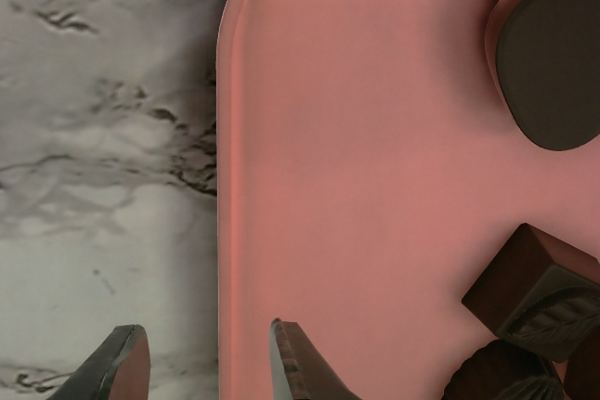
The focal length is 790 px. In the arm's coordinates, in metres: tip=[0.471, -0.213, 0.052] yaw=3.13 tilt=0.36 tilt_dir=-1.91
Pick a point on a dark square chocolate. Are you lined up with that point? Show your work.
Dark square chocolate: at (528, 273)
Spot straight below the gripper: (187, 196)
Offset right in the image ≈ 0.079 m
Offset up in the image ≈ -0.021 m
Image right, in the arm's axes = (cos(yaw), sin(yaw)) = (cos(3.13), sin(3.13)) = (-1.000, 0.012)
Image up, in the arm's axes = (-sin(yaw), cos(yaw)) = (-0.012, -1.000)
Move = offset right · image right + offset up · image up = 0.079 · (-1.000, 0.012) + (-0.021) · (-0.012, -1.000) = (-0.079, 0.022) m
New position = tip + move = (0.471, -0.213) + (-0.079, 0.022) = (0.392, -0.191) m
Distance to move = √((-0.079)² + 0.022²) = 0.082 m
Lined up (within 0.02 m)? 0.082 ≥ 0.02, so no
